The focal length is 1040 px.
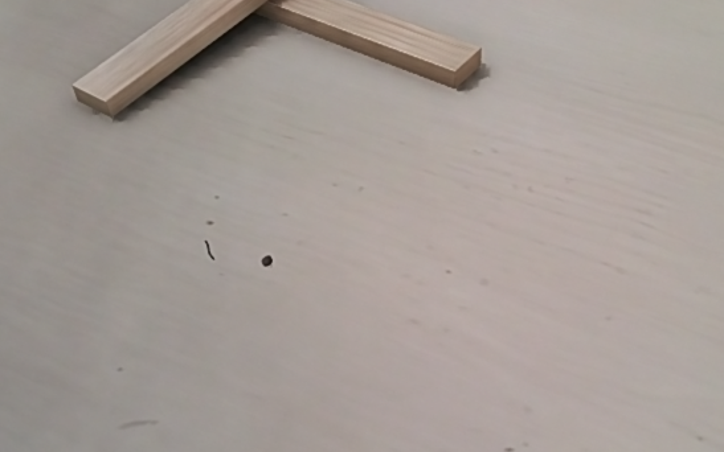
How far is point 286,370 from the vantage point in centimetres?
26.2

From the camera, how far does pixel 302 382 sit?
25.9 centimetres

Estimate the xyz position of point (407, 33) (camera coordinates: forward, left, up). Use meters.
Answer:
(0.371, -0.016, 0.068)

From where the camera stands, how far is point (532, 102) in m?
0.349

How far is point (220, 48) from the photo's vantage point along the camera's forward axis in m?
0.383

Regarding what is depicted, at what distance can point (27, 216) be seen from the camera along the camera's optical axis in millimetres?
313

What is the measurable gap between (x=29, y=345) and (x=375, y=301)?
9.1 cm

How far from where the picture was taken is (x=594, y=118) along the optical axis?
34.1cm

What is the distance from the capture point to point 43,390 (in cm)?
26.0

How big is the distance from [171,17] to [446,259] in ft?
0.495

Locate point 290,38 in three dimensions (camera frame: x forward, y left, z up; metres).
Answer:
(0.386, 0.026, 0.069)

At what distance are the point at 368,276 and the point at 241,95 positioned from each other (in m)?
0.101

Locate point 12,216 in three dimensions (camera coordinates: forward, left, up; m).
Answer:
(0.313, 0.105, 0.003)

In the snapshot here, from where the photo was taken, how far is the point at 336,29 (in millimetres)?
377

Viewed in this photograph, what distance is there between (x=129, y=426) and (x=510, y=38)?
0.677 ft

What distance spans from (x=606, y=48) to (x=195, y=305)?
182 millimetres

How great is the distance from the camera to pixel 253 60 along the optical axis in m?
0.376
